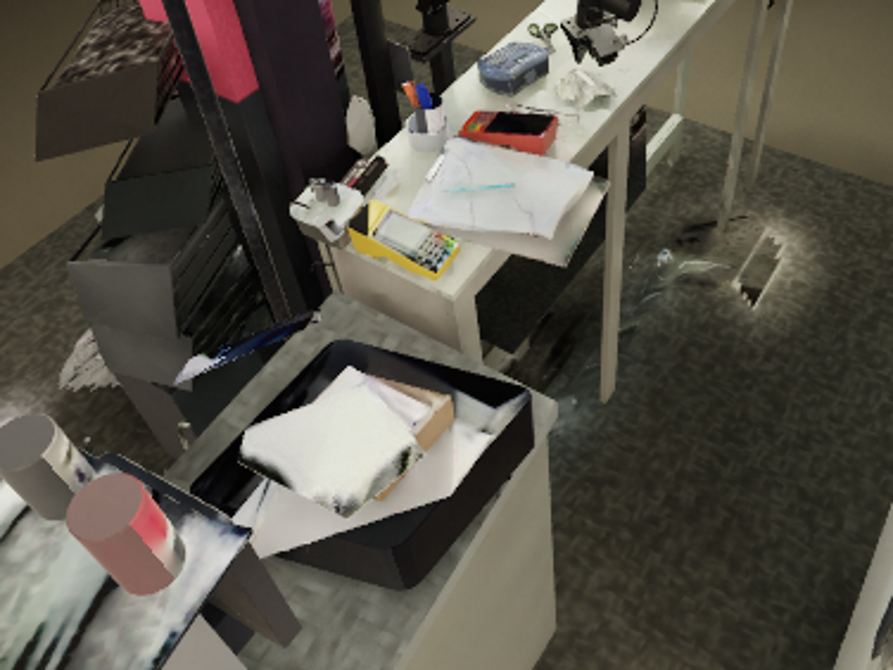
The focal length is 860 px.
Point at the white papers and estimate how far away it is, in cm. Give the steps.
Pixel: (480, 210)
Edge pixels: (426, 175), (567, 210)
Span in pixels = √((567 − 426)² + (210 − 175)²) = 145 px
Real span ≈ 29.3 cm
Depth = focal length × real span ÷ span in pixels = 860 × 29.3 ÷ 145 = 173.8 cm
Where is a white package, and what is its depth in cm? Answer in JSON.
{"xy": [378, 421], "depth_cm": 123.9}
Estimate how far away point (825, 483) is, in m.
2.550
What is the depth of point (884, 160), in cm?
350.0
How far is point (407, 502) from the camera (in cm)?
123.0
